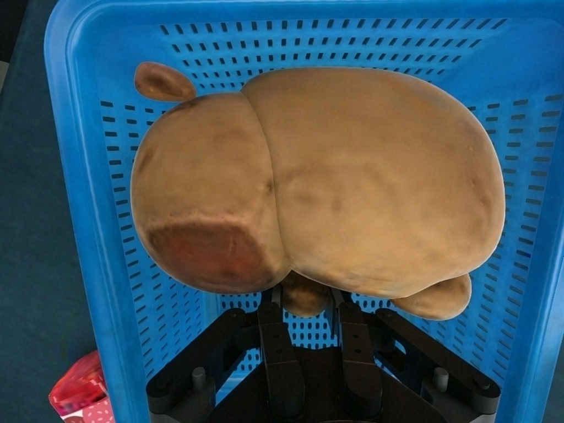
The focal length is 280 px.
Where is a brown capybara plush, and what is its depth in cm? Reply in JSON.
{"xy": [297, 168], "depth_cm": 12.3}
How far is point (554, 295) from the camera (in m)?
0.151
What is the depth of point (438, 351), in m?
0.120
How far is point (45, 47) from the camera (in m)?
0.124
